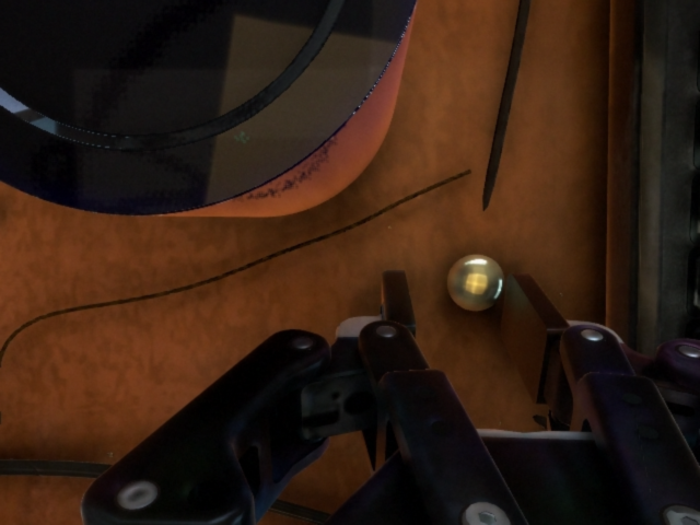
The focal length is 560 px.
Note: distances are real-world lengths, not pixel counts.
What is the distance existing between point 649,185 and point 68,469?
0.188m

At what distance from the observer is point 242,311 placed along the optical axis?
0.581ft

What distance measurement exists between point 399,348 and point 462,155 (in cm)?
7.7

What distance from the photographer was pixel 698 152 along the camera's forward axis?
0.476ft

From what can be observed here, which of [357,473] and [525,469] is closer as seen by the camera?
[525,469]

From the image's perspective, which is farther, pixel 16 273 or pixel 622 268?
pixel 16 273

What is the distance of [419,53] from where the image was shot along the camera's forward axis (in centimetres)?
16.8

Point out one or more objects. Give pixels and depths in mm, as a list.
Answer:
- small shiny ball (487, 280): 165 mm
- long black cable (78, 467): 172 mm

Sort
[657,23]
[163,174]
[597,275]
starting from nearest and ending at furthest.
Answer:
[163,174], [657,23], [597,275]

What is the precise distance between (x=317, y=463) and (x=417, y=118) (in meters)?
0.114

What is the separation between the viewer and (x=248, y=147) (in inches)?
2.99

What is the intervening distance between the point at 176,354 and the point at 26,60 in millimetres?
117

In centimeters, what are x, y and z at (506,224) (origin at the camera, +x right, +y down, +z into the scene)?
(4.8, -1.2, 17.2)

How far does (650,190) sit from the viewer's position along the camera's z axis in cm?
14.6

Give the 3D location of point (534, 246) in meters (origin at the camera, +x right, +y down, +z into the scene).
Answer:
(0.057, -0.005, 0.173)

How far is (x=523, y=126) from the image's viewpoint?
0.169 meters

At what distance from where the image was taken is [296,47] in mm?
76

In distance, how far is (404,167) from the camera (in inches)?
6.76
